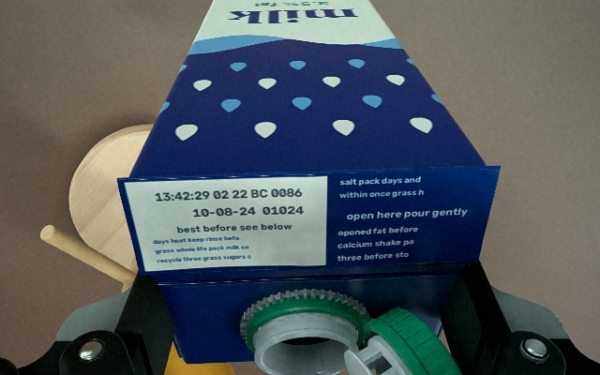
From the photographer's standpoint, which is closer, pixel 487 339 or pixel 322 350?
pixel 487 339

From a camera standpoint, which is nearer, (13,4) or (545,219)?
(13,4)

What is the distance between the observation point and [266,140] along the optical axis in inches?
4.27

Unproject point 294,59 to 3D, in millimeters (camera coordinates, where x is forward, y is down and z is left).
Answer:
(154, -41, 2)

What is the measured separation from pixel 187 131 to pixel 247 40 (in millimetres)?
72

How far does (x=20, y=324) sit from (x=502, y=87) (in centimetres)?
47.7

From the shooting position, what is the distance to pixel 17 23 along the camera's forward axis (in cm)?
33.2

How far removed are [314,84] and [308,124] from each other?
0.03 meters

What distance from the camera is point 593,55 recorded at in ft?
1.28

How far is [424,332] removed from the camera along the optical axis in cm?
10.8

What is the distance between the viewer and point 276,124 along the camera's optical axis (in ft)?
0.38

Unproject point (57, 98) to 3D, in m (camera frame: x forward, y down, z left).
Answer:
(0.359, -0.065, 0.179)

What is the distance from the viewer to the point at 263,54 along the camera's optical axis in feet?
0.52

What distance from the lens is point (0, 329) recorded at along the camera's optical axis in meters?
0.45

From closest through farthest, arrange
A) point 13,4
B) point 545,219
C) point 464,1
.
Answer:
point 13,4, point 464,1, point 545,219

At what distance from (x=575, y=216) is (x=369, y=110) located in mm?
427

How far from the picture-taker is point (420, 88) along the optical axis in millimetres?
133

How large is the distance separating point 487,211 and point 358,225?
2.7cm

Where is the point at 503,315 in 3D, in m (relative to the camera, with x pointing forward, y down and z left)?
(0.103, 0.027, -0.043)

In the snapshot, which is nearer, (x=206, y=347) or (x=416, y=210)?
(x=416, y=210)

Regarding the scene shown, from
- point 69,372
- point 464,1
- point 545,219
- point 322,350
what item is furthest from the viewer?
point 545,219

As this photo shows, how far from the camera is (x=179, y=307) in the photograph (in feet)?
0.39

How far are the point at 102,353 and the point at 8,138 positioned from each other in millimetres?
339
